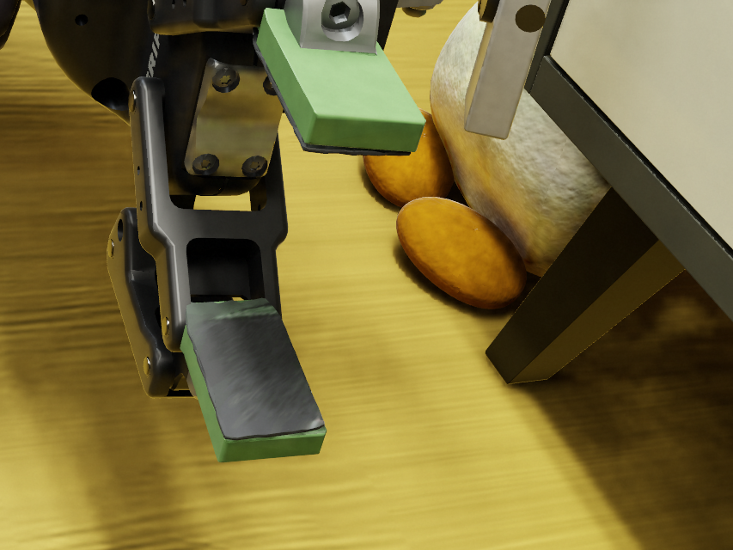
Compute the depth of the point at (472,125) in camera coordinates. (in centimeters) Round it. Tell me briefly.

The z-distance from the camera to the point at (472,125) is 48 centimetres.

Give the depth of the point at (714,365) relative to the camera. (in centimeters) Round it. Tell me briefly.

The z-distance from the camera to the point at (714,365) is 65 centimetres.

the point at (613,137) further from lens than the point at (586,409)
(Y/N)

N

